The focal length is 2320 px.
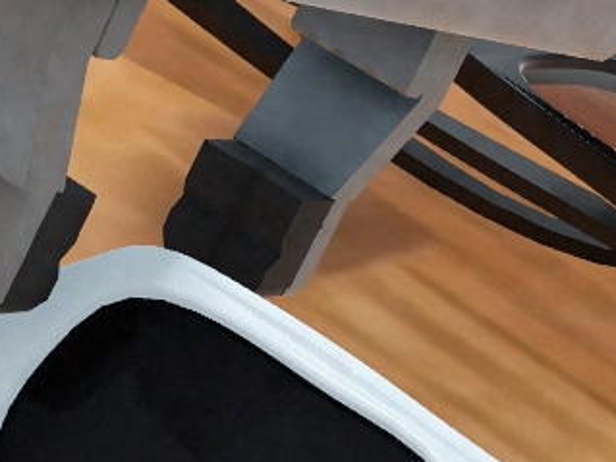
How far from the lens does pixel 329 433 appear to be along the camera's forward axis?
0.263m

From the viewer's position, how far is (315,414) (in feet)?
0.868

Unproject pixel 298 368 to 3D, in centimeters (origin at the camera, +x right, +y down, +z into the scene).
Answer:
(-0.1, 1.6, 26.5)

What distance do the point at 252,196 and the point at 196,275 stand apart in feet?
0.166

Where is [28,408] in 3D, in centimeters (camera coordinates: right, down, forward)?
(-3.3, 2.1, 27.0)

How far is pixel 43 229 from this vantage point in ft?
0.859

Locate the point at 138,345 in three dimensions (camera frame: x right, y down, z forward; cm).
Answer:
(-2.0, 1.3, 27.0)

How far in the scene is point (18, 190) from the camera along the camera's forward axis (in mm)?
256

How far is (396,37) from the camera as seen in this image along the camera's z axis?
322 millimetres

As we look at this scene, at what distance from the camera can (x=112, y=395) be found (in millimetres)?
268

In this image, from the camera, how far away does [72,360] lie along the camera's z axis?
271mm

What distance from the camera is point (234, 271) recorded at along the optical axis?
32.1cm

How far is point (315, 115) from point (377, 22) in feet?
0.053

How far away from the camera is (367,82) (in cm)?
33.0
